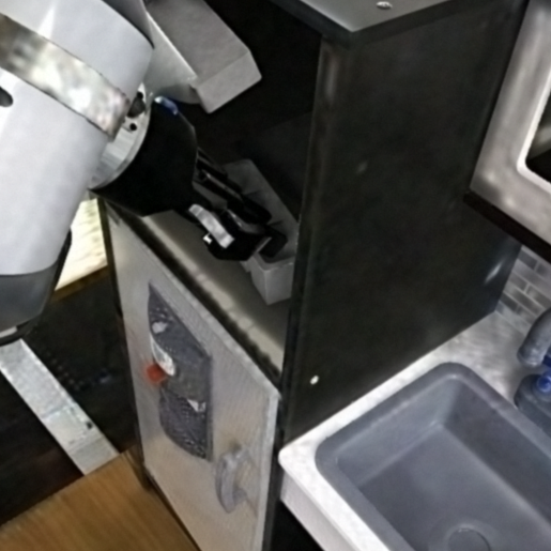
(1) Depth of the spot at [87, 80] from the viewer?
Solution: approximately 0.297 m
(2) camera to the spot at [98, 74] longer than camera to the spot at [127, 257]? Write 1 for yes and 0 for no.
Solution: 0
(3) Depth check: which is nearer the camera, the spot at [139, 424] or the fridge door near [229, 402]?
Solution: the fridge door near [229, 402]
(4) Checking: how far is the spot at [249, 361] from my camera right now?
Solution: approximately 0.579 m
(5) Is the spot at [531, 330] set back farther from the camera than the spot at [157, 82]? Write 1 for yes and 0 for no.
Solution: 1
